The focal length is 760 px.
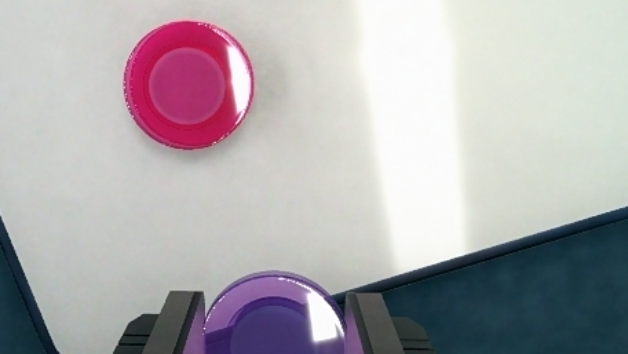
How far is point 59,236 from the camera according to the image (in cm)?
19.5

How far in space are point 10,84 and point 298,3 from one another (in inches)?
2.97

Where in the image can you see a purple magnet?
(294, 318)

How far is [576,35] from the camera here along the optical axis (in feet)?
0.625

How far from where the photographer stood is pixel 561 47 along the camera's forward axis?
0.627 ft

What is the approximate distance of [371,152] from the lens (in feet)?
0.638

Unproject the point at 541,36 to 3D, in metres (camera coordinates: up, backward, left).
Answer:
(0.034, -0.190, -0.055)

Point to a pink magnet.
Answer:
(194, 97)

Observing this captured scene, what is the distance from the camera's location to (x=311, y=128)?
19.2 centimetres

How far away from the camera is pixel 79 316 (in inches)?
7.89

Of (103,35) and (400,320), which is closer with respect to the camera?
(400,320)

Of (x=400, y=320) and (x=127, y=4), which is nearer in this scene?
(x=400, y=320)

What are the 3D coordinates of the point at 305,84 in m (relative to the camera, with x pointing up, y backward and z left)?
(0.023, -0.190, 0.002)

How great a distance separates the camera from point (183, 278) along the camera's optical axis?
19.9 cm

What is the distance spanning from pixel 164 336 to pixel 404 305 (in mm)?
95

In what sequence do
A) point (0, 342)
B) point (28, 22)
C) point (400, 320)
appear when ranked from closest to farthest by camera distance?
point (400, 320)
point (28, 22)
point (0, 342)

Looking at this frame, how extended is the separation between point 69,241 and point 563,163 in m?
0.128

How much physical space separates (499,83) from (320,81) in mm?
44

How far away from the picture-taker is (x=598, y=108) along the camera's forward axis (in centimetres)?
19.5
